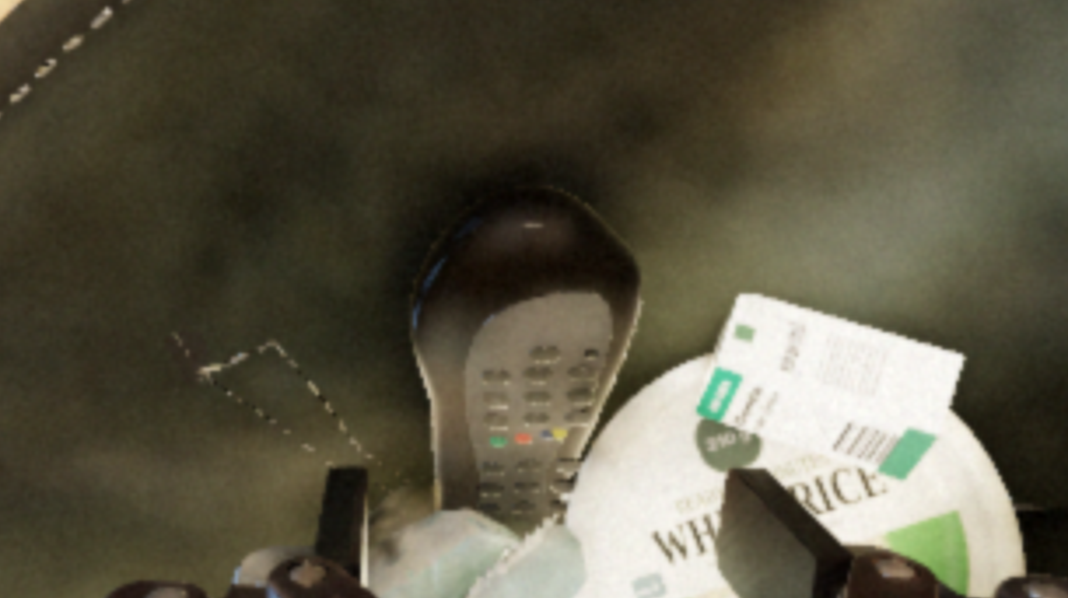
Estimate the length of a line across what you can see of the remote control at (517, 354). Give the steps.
Actual size ≈ 6.1 cm
Opposite edges: (410, 319), (612, 386)
Size in pixels = sqrt((612 - 410)^2 + (386 - 319)^2) = 213 px
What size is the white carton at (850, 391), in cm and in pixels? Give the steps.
Actual size ≈ 6.8 cm
Opposite edges: (714, 347), (945, 422)
Size in pixels = sqrt((945 - 714)^2 + (422 - 347)^2) = 243 px
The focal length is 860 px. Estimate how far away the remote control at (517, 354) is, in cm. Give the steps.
Depth = focal length * actual size / size in pixels = 860 * 6.1 / 213 = 24.6 cm
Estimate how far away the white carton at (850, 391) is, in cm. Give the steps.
Depth = focal length * actual size / size in pixels = 860 * 6.8 / 243 = 24.1 cm
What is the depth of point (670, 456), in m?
0.28
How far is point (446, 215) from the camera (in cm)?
21.5
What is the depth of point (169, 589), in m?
0.11
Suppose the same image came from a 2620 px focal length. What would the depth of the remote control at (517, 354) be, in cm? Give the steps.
Depth = focal length * actual size / size in pixels = 2620 * 6.1 / 213 = 75.0 cm
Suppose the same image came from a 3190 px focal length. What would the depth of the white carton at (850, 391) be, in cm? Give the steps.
Depth = focal length * actual size / size in pixels = 3190 * 6.8 / 243 = 89.3 cm
